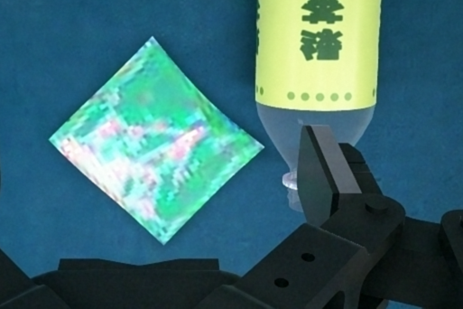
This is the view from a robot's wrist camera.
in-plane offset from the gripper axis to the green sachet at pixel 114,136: Left 3 centimeters and down 10 centimeters
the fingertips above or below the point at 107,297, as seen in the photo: Above
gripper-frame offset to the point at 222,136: Right 4 centimeters, down 10 centimeters and forward 19 centimeters
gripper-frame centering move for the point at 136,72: Left 1 centimeter and down 6 centimeters
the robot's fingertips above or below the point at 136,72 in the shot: Below
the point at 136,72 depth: 40 centimeters
